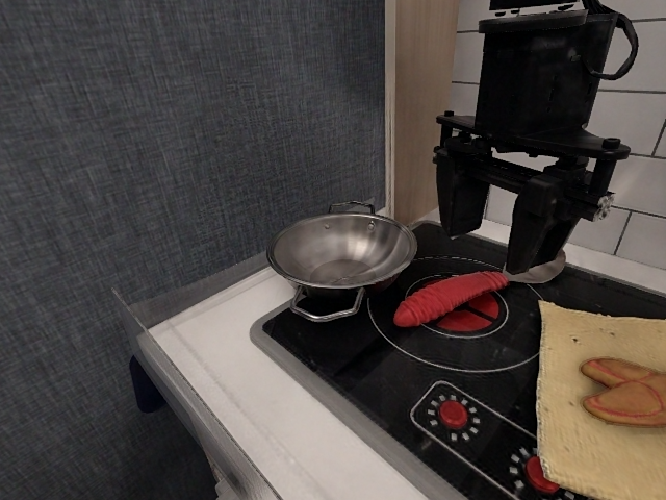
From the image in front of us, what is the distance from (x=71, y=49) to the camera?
0.220 meters

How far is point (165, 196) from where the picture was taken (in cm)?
28.9

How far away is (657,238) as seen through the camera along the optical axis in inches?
9.62

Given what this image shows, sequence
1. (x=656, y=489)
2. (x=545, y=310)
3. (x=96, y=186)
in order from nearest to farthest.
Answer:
(x=656, y=489) → (x=545, y=310) → (x=96, y=186)

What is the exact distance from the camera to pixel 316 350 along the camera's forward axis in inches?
7.82

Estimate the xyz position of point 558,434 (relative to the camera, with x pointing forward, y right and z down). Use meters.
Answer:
(0.143, 0.089, 0.073)

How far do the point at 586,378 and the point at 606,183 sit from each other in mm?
89

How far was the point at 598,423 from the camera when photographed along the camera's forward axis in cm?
14.7

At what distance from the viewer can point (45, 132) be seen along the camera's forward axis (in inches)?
8.83

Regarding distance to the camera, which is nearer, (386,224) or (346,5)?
(386,224)

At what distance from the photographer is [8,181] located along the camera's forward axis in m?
0.220

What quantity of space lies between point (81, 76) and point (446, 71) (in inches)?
10.27

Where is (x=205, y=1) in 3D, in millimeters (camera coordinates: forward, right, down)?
(264, -93, -181)

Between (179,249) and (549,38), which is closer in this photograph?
(549,38)

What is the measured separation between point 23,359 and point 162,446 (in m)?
0.173

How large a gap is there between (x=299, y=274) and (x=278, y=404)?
99 mm

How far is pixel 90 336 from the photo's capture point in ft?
0.929
